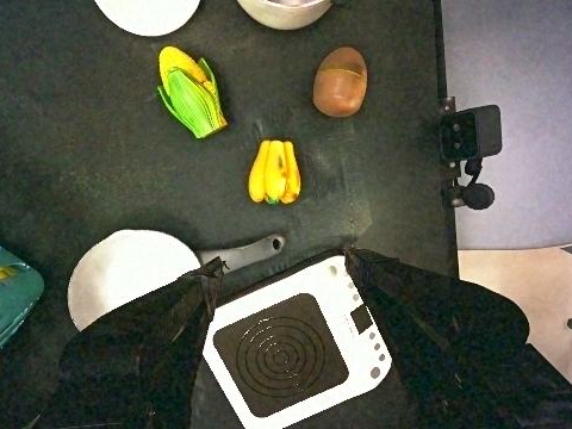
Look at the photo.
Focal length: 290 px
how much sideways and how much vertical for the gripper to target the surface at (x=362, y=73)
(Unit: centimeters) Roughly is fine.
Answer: Slide 8 cm to the right and 8 cm up.
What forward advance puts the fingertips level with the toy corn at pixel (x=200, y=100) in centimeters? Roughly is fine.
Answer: Approximately 15 cm.
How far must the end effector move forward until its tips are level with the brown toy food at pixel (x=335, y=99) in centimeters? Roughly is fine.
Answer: The brown toy food at pixel (x=335, y=99) is 15 cm ahead.
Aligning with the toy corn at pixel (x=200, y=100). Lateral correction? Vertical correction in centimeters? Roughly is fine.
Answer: Jog 6 cm to the left and 6 cm up.
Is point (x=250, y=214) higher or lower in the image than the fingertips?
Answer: In the image, point (x=250, y=214) appears higher than the fingertips.
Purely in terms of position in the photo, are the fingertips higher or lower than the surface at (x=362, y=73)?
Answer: In the photo, the fingertips appear lower than the surface at (x=362, y=73).
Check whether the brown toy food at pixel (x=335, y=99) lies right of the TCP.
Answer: Yep.
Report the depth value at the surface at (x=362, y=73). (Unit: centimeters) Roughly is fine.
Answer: The surface at (x=362, y=73) sits about 25 cm away.
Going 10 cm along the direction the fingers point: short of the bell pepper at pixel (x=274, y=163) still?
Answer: Yep.
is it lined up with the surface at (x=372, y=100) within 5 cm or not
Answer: Nope.
